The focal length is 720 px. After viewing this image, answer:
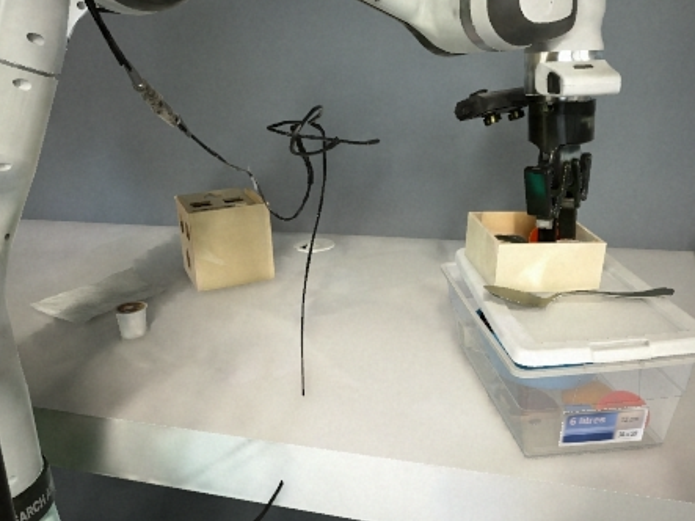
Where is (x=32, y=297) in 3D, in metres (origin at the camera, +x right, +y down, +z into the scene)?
(-0.558, 0.065, 1.272)

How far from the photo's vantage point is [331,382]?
931 mm

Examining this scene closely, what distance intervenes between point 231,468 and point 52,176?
3.741ft

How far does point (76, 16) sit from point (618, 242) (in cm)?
108.9

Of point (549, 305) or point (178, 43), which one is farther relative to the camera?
point (178, 43)

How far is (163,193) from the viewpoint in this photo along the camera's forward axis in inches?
64.67

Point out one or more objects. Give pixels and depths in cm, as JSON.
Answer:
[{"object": "wooden shape sorter cube", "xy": [218, 248], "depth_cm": 124.8}, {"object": "serviette", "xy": [116, 292], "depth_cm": 125.6}, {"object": "clear plastic container", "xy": [626, 415], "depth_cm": 73.7}, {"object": "silver spoon", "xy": [516, 297], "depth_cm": 84.2}]

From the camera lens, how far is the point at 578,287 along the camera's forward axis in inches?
34.39

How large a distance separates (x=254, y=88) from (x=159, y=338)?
63.0 cm

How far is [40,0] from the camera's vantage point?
0.542 m

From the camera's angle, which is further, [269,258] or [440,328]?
[269,258]

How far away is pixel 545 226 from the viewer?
2.802ft

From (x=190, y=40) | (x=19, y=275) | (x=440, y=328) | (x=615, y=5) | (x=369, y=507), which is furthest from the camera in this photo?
(x=190, y=40)

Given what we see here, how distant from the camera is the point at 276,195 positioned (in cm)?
155.7

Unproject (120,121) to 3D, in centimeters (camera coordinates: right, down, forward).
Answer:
(-50.9, -31.0, 161.6)

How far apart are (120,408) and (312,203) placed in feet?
2.446

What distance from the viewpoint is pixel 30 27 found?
1.774 feet

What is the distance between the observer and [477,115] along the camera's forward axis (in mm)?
851
